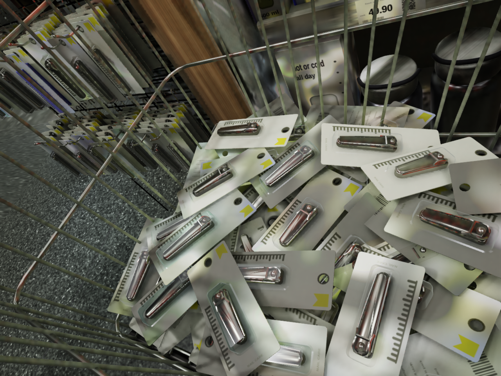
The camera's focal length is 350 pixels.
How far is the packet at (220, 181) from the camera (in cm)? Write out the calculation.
Actual size: about 12.1 cm
Edges: (180, 206), (268, 152)
Apparent size = sqrt((268 - 180)^2 + (206 - 152)^2) = 103 px
Distance = focal length * actual size / apparent size = 350 * 12.1 / 103 = 41.1 cm
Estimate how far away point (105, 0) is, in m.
0.467
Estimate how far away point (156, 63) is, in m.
0.544
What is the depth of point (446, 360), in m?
0.247
